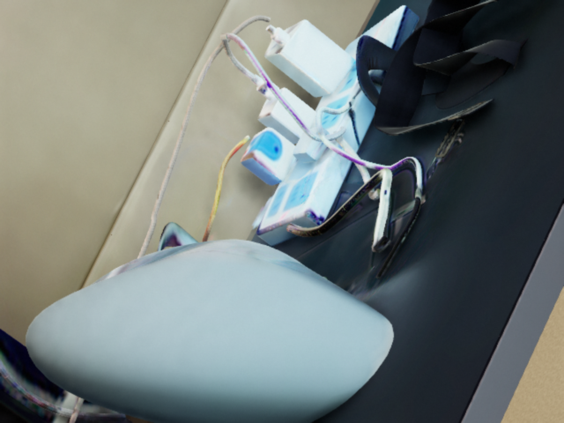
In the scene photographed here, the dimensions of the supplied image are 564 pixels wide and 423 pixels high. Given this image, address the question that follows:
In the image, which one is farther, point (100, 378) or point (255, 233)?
point (255, 233)

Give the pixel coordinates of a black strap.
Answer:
[441, 42]

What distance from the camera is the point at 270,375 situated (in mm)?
1655

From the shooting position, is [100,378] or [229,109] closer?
[100,378]

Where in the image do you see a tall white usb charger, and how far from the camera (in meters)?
(320, 71), 1.950 meters

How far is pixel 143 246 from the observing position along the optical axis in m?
1.838

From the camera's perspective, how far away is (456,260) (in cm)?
165.9

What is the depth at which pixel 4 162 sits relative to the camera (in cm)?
186.3

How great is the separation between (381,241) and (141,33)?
32.8 centimetres

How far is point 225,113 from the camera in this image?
6.485 feet

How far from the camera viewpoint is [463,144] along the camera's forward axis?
175.9cm

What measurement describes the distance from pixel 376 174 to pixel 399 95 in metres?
0.085

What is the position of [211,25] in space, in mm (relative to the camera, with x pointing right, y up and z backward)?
(-62, 163, -1977)

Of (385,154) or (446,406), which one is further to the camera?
(385,154)

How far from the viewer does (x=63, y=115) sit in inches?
74.60

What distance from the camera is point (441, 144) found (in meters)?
1.780

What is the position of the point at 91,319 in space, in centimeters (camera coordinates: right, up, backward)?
(-14.4, -8.1, -169.5)

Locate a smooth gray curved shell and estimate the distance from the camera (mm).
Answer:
[106,344], 1683 mm

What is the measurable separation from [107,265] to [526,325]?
1.538 ft

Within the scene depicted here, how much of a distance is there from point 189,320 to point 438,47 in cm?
34.0
